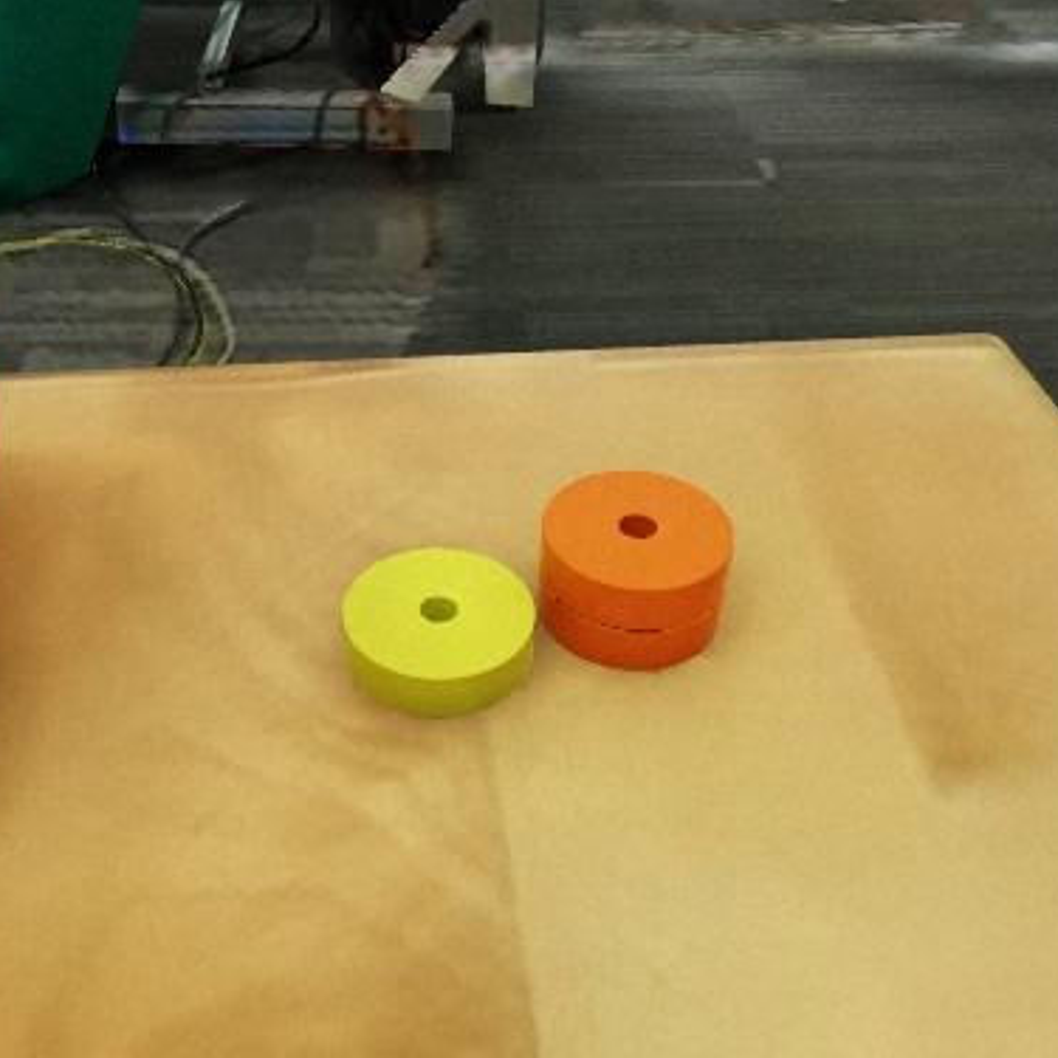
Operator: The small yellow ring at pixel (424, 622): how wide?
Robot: 1.4 inches
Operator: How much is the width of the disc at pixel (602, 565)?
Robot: 1.4 inches
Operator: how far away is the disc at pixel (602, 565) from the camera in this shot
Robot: 9.9 inches
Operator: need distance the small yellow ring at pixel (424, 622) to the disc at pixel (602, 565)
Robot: 1.3 inches
